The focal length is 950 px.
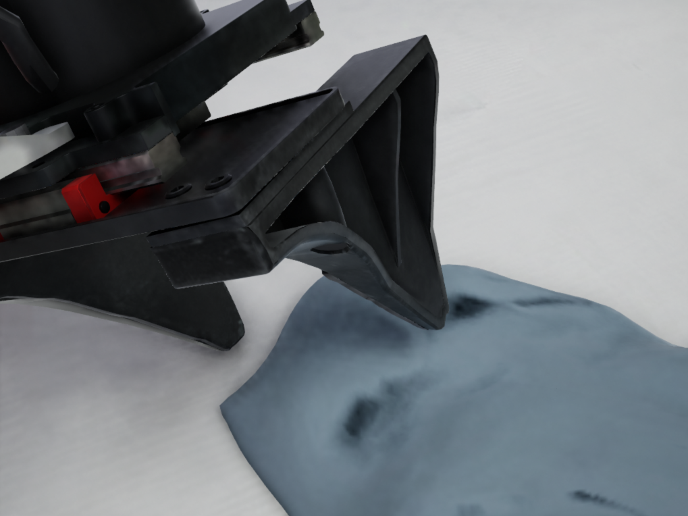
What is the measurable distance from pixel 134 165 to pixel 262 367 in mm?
132

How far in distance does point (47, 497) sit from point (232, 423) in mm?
56

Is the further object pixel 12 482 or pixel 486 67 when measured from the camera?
pixel 486 67

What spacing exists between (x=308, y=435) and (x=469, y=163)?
161 millimetres

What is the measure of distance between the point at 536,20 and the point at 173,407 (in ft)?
0.922

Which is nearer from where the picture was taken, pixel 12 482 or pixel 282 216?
pixel 282 216

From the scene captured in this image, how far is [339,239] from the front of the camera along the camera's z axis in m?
0.195

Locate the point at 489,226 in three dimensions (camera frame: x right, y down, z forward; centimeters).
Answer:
(5.5, -1.2, 35.7)

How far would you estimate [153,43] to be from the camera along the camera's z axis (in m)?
0.197

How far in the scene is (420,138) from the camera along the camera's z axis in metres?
0.248

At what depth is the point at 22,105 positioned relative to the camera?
194 millimetres

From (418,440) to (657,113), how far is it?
0.728 feet

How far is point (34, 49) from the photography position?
0.580 ft

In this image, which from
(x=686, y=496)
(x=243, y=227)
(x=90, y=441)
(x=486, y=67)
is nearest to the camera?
(x=243, y=227)

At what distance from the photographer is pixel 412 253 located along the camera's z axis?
253 mm

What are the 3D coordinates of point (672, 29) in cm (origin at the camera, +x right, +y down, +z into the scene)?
(16.0, -11.1, 46.3)

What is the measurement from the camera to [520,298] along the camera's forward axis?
1.004 ft

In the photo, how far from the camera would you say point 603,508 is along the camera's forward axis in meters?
0.230

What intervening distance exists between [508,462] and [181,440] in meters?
0.100

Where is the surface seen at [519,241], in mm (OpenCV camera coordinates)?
(65, -6, 350)

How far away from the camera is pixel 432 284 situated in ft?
0.863

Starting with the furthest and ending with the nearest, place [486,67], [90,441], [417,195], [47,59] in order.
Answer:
[486,67], [90,441], [417,195], [47,59]

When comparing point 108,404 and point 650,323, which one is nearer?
point 108,404
